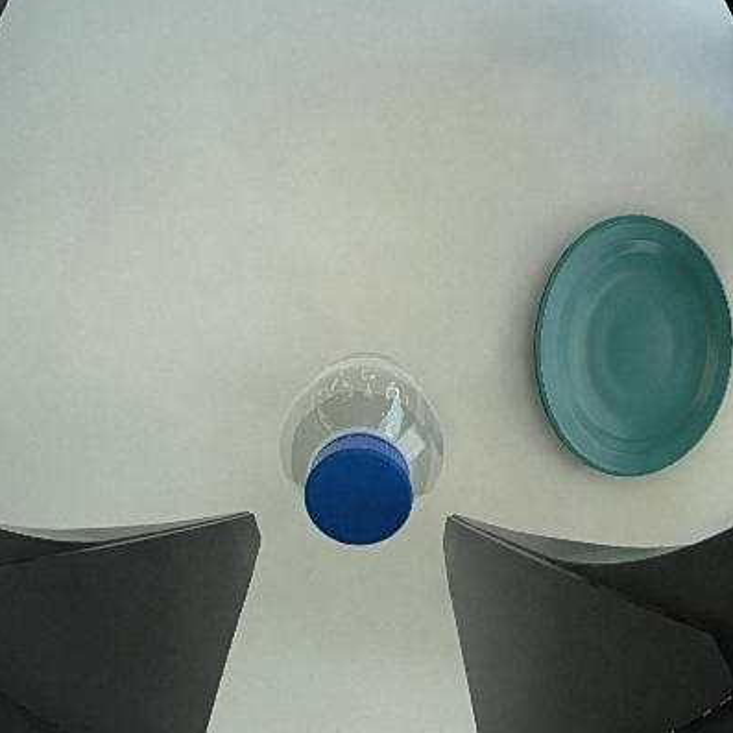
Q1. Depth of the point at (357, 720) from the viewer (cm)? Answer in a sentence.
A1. It's about 27.2cm away.

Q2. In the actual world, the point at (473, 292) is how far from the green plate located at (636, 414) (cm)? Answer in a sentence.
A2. That's roughly 13.8cm.

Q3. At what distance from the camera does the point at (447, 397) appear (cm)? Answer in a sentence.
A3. The depth is 23.6cm.

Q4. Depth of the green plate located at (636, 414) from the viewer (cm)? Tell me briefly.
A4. Maybe 23.0cm.

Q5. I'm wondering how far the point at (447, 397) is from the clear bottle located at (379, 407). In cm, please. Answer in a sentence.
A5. I'd say 11.6cm.

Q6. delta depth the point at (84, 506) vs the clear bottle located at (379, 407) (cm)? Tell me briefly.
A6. Around 12.2cm, I think.

